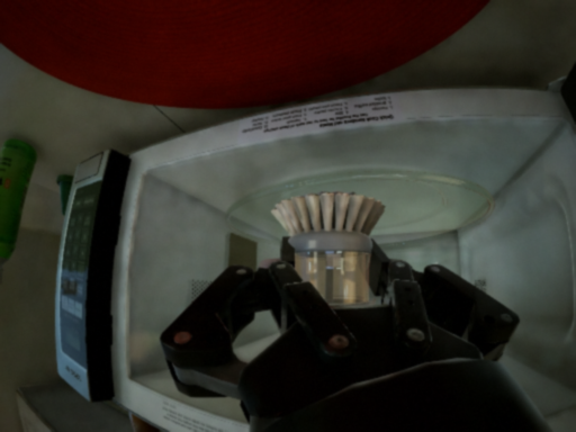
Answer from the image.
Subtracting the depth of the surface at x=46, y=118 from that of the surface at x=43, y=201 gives 38.0 cm.
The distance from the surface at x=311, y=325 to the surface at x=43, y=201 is 93.7 cm.
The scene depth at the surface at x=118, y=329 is 20.8 cm.
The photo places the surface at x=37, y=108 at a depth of 18.6 cm.
